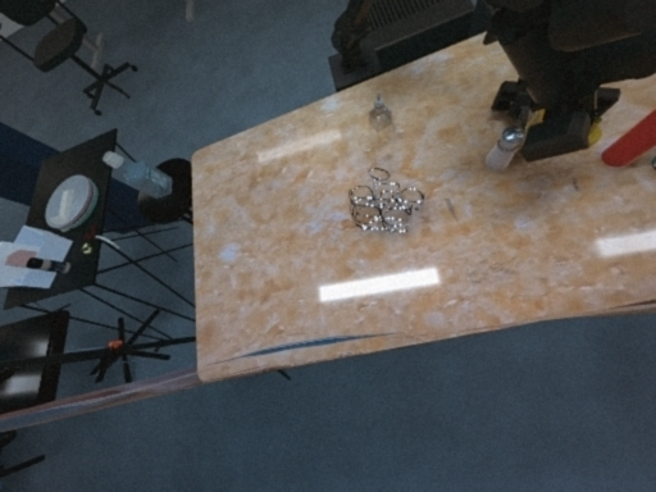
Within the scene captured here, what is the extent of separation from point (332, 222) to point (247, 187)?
0.287 meters

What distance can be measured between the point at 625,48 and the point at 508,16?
0.121m

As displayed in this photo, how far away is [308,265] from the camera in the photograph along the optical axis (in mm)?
581

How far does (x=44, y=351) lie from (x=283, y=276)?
48.22 inches

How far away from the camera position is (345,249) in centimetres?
56.7

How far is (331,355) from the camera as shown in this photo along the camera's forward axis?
0.510 meters

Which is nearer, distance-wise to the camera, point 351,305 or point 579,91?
point 579,91

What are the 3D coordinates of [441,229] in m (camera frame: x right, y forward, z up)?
(0.246, 0.521, 0.035)

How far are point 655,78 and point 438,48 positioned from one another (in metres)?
0.593

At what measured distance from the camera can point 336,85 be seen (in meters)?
0.720

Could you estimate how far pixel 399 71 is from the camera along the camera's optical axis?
670 mm

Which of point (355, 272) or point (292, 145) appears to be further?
point (292, 145)

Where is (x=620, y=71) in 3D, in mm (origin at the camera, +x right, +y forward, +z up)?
(315, 258, 188)

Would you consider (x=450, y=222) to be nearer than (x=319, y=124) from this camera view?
Yes

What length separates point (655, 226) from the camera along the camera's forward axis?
0.425 m

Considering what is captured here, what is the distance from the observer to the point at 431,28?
804 mm

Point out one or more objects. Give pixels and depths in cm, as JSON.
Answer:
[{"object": "clear seasoning bottle", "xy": [383, 122], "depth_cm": 53.5}, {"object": "white seasoning bottle", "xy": [496, 159], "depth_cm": 49.8}, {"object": "red ketchup squeeze bottle", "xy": [615, 154], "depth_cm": 44.8}]

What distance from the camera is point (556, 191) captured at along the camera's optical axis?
0.482 metres
